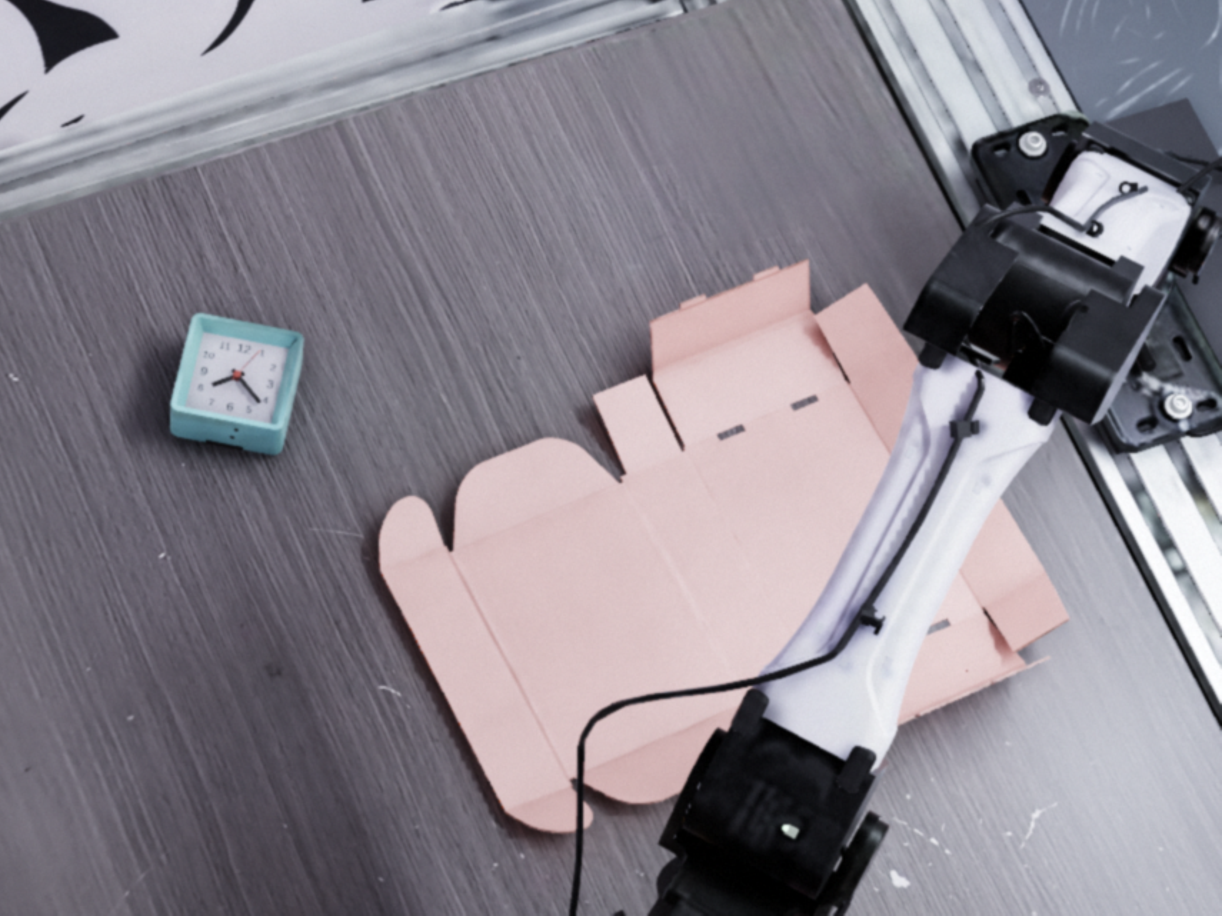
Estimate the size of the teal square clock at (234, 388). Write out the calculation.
True size ~ 6.7 cm
Opposite edges: (223, 447), (248, 321)
Apparent size = sqrt((248 - 223)**2 + (447 - 321)**2) = 128 px
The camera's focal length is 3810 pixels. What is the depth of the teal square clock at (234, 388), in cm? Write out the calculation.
Depth = focal length * true size / apparent size = 3810 * 6.7 / 128 = 199.4 cm
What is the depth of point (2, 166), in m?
2.124
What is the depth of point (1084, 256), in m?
1.705
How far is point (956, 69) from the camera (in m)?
2.149
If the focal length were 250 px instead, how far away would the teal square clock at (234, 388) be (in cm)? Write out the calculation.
Depth = focal length * true size / apparent size = 250 * 6.7 / 128 = 13.1 cm
